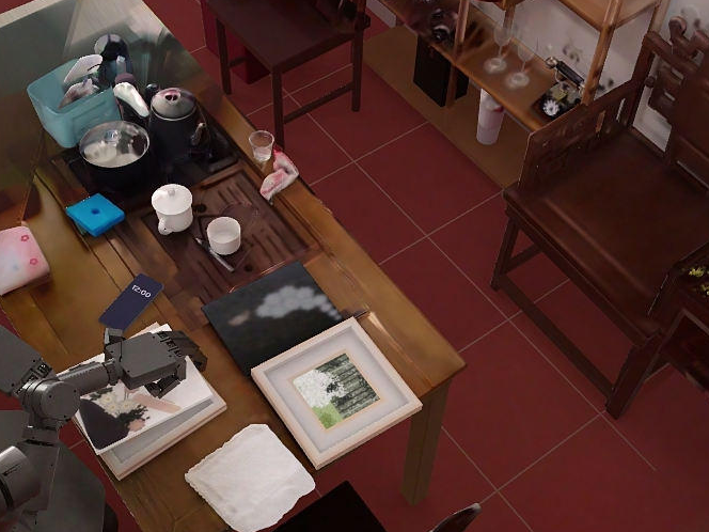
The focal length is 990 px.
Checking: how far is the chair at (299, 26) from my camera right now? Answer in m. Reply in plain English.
Approximately 3.22m.
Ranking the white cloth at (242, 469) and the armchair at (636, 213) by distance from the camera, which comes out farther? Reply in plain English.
The armchair is the farther one.
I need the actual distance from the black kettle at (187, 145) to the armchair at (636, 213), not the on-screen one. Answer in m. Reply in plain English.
~1.22m
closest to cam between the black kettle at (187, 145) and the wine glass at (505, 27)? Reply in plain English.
The black kettle is the nearer one.
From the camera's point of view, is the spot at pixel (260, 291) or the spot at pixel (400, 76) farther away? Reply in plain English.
It's the spot at pixel (400, 76).
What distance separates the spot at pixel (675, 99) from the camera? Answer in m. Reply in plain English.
2.64m or so.
